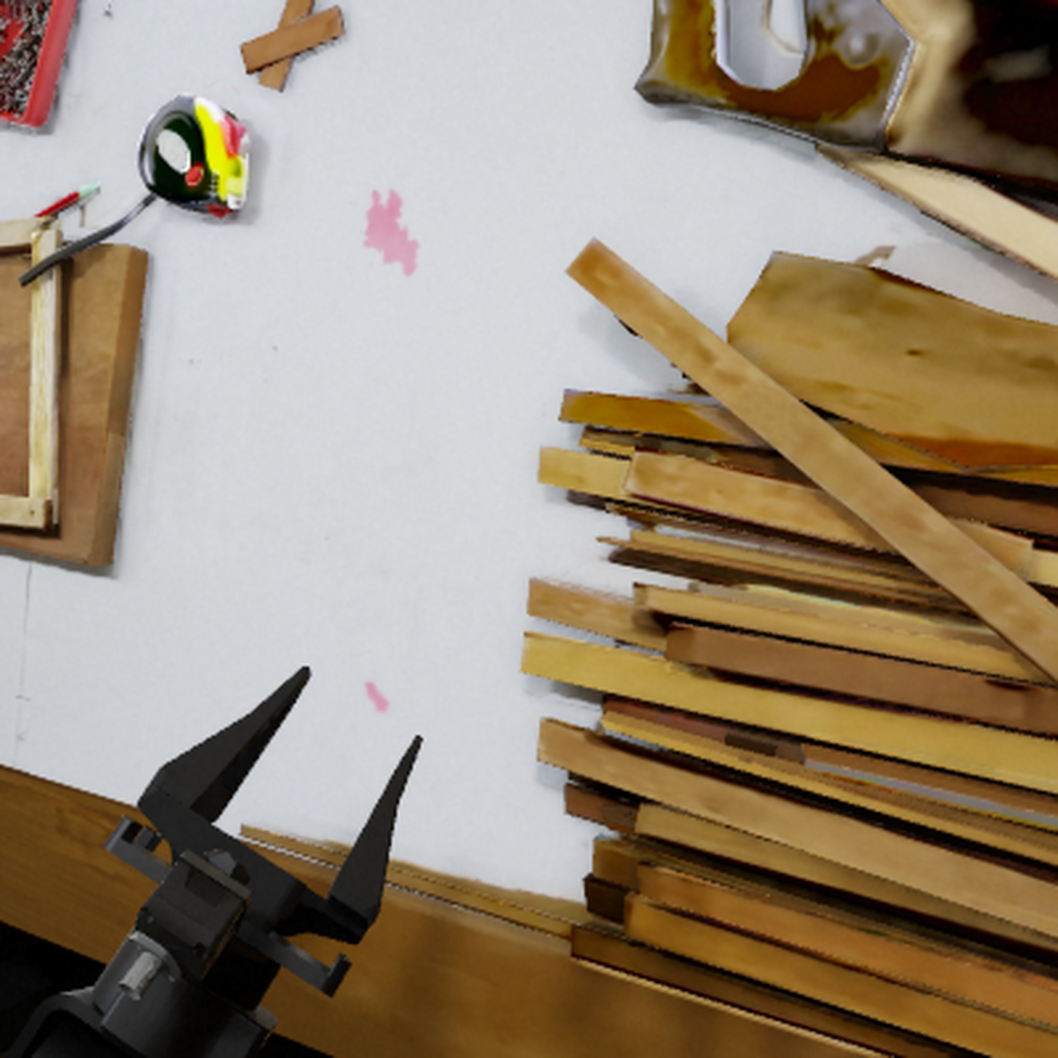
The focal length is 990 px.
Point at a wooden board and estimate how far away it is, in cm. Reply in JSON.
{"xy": [935, 398], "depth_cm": 42.6}
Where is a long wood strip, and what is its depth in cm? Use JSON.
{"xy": [1030, 622], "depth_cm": 41.0}
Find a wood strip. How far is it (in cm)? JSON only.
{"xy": [897, 953], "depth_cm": 44.4}
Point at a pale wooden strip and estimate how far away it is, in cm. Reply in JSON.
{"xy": [990, 215], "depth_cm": 43.8}
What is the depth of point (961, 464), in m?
0.422
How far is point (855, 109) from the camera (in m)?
0.448
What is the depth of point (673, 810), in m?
0.492
